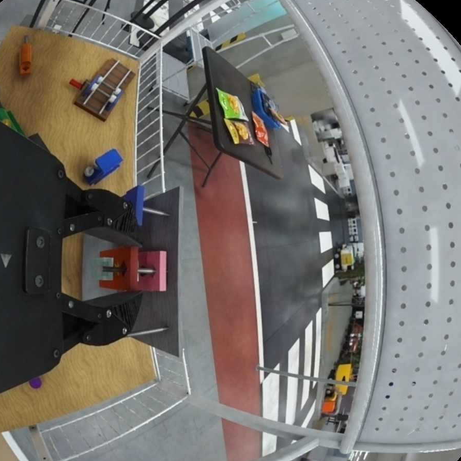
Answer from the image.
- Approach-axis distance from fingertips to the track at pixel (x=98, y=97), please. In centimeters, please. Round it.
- 4 cm.
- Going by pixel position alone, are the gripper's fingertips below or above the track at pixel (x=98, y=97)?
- Below.
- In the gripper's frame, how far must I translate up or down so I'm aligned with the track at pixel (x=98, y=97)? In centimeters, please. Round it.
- Up: 28 cm.
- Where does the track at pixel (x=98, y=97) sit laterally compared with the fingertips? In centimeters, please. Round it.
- Left: 13 cm.
